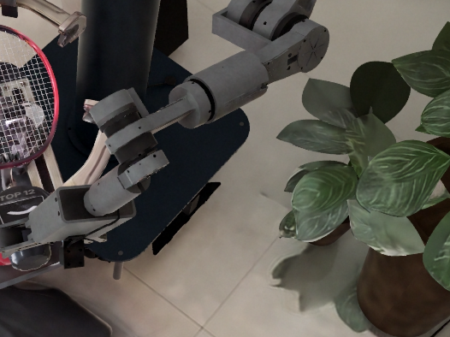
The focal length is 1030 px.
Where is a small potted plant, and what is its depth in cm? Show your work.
Pixel: (343, 117)
Edges: (284, 237), (378, 60)
Size in the image = √((378 − 284)² + (237 − 60)²) = 200 px
Real size ≈ 47.2 cm
Distance from the camera = focal length × real size / size in the image = 1030 × 47.2 / 200 = 243.1 cm
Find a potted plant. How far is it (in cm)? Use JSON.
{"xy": [429, 209], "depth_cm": 215.7}
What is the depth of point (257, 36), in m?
1.24
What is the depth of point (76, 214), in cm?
117.4
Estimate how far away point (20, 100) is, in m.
1.66
